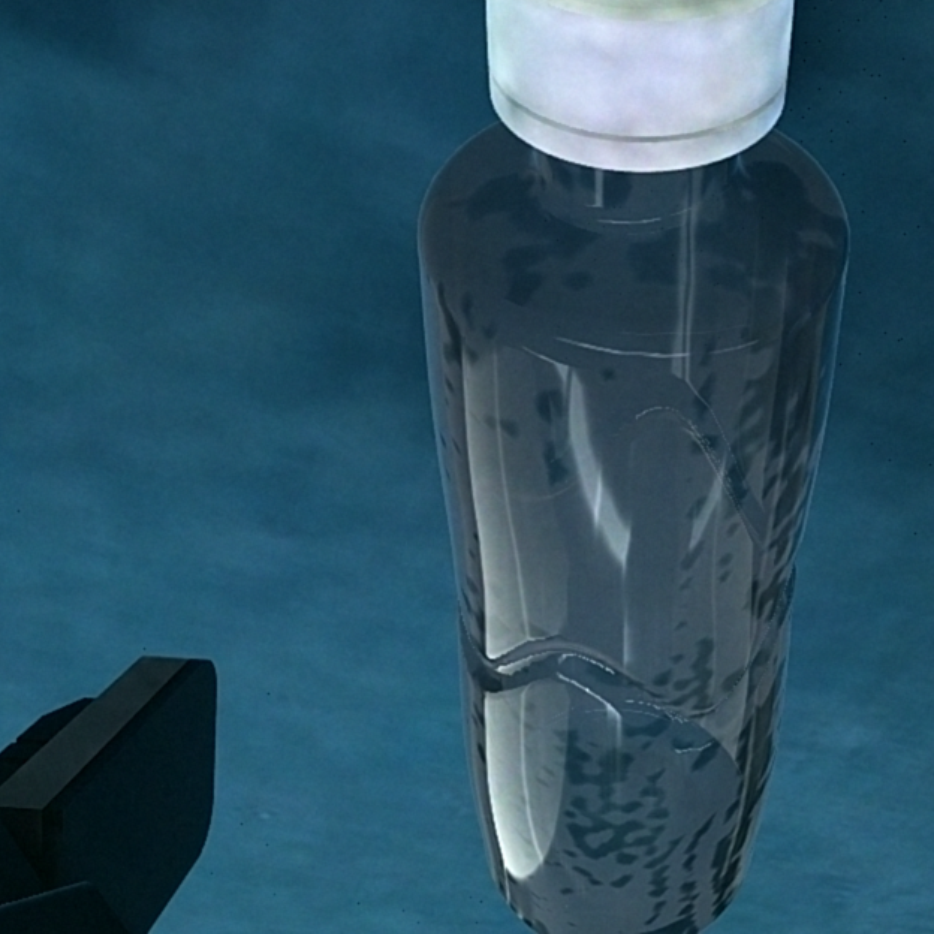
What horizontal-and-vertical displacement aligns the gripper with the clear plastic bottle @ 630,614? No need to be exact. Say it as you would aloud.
right zero centimetres; up one centimetre
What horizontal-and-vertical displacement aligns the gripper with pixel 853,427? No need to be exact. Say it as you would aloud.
right four centimetres; up two centimetres
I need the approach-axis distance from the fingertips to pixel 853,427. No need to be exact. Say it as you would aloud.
seven centimetres
